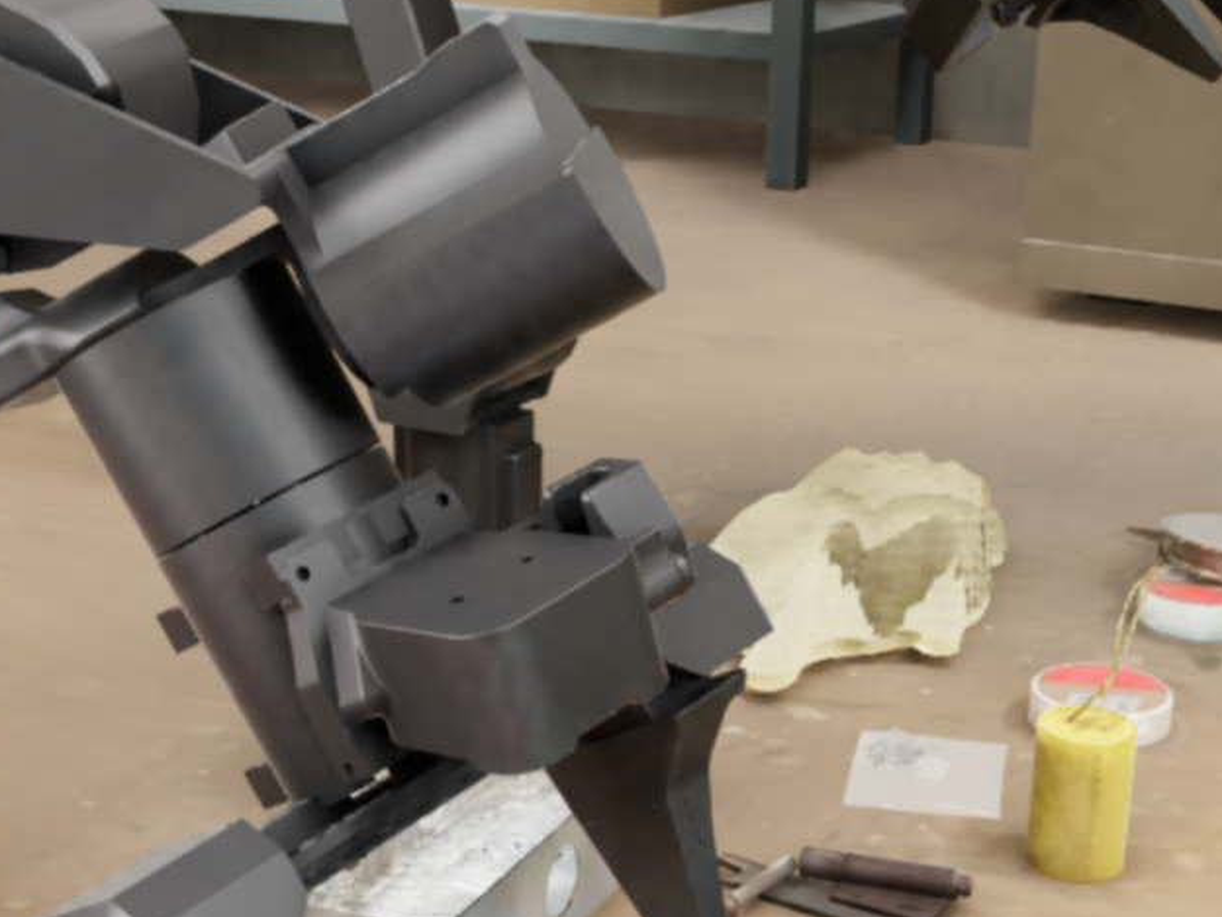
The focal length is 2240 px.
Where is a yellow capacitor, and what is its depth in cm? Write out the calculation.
Pixel: (1083, 765)
Edges: (1043, 713), (1135, 726)
Size in pixels = sqrt((1135 - 1043)^2 + (726 - 713)^2) = 93 px
True size: about 3.3 cm
Depth = focal length * true size / size in pixels = 2240 * 3.3 / 93 = 79.5 cm
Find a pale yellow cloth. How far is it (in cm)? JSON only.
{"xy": [862, 535], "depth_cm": 105.1}
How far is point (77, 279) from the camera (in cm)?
169.3
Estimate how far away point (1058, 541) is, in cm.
117.5
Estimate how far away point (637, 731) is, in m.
0.535
